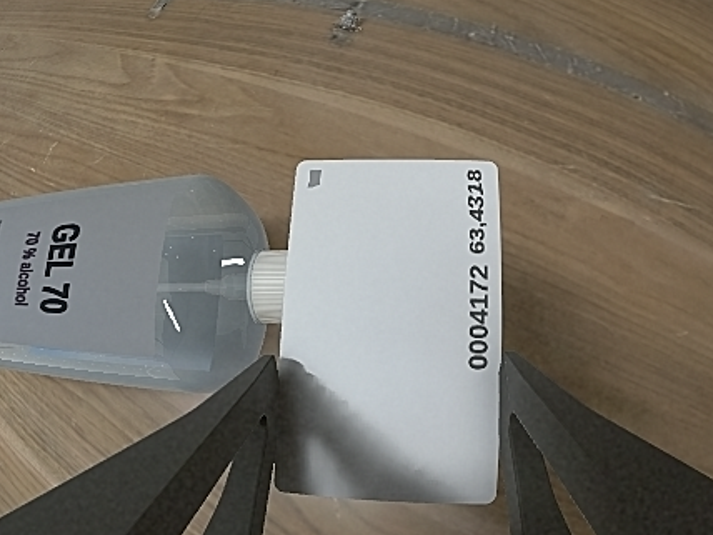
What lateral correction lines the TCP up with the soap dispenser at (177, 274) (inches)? left by 3.1
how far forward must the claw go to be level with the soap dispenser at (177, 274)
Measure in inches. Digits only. 2.4
